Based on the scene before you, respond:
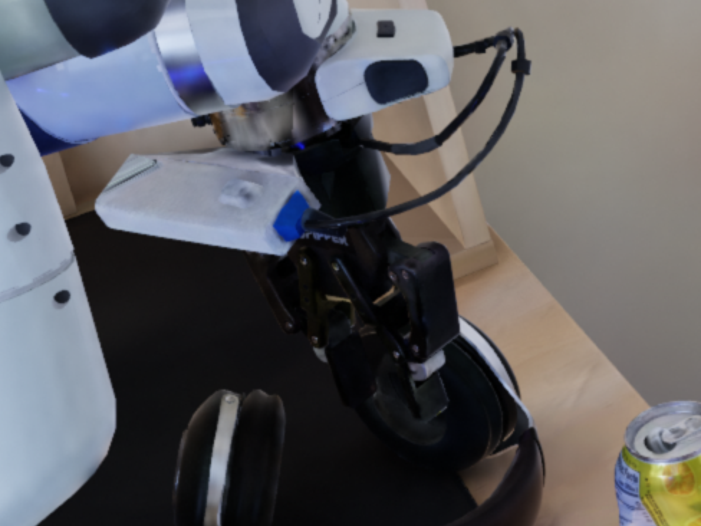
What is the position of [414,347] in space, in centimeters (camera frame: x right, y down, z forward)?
(3.3, 4.4, 288.8)

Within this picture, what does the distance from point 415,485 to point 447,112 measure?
27.3 centimetres

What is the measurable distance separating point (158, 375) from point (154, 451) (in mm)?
65

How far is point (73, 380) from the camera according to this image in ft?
7.583

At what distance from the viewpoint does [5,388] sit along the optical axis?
229.2 cm

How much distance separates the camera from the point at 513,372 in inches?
125.37

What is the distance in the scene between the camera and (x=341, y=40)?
9.318ft

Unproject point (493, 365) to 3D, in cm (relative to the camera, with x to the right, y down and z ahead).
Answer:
(8.2, 5.9, 316.1)

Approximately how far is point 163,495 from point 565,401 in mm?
245

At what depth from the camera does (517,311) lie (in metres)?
3.360

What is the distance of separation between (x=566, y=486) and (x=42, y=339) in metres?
0.913

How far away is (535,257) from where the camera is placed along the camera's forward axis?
376.1cm

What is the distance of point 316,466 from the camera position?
10.671 ft

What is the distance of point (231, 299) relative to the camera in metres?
3.417

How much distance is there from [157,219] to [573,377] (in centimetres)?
50.7

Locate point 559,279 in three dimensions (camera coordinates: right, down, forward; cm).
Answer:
(14.3, 1.1, 377.4)

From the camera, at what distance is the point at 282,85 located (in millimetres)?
2743
